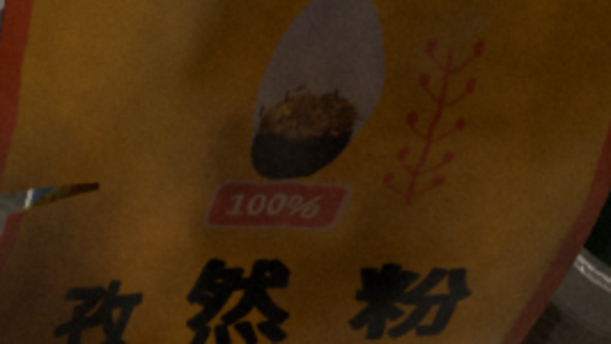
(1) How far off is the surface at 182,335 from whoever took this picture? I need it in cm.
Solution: Around 26.7 centimetres.
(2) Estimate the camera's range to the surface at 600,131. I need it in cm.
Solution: Around 26.9 centimetres.
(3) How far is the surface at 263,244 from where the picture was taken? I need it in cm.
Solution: Around 26.3 centimetres.
